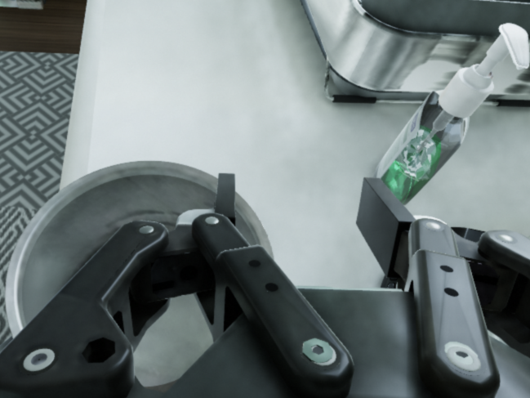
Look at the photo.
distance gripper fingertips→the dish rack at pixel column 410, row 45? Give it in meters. about 0.269 metres
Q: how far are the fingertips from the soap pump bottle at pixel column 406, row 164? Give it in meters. about 0.215 metres
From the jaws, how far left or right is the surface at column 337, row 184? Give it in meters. right by 0.078 metres
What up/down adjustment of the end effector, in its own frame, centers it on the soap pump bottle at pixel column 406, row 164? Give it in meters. down by 0.051 metres
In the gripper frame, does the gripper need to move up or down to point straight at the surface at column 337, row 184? down
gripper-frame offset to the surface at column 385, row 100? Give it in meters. right by 0.154 metres, down by 0.029 metres and forward by 0.321 metres
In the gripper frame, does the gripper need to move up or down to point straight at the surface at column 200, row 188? down
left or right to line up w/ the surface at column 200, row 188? left
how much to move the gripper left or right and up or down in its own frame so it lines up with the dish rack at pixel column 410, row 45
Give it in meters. right by 0.134 metres and up by 0.041 metres
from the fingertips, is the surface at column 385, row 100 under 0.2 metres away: no
